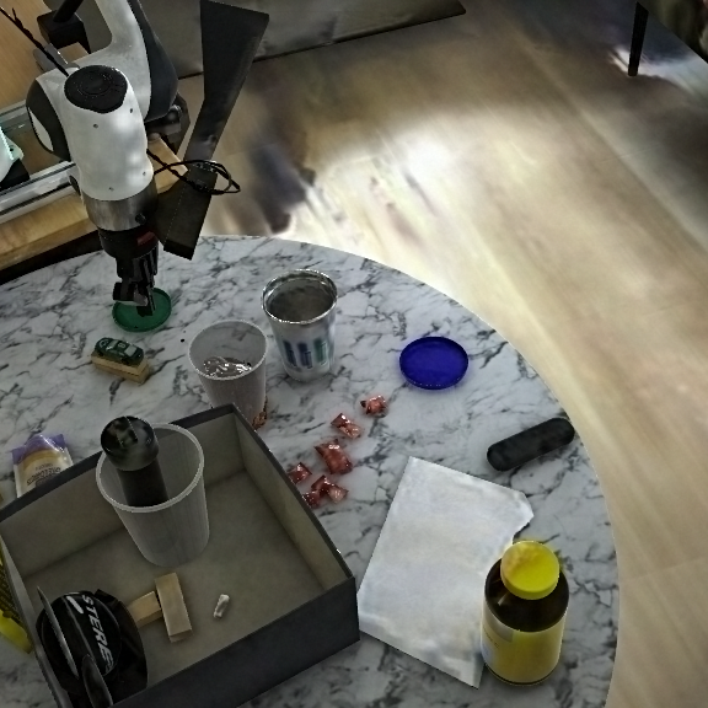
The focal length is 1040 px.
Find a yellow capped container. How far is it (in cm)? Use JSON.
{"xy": [532, 645], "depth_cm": 98.1}
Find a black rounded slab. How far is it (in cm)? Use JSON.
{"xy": [537, 438], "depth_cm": 122.6}
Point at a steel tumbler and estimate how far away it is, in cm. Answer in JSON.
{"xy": [299, 310], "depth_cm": 136.3}
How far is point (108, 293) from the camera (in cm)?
153.2
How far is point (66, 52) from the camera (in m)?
1.926
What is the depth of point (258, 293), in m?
1.487
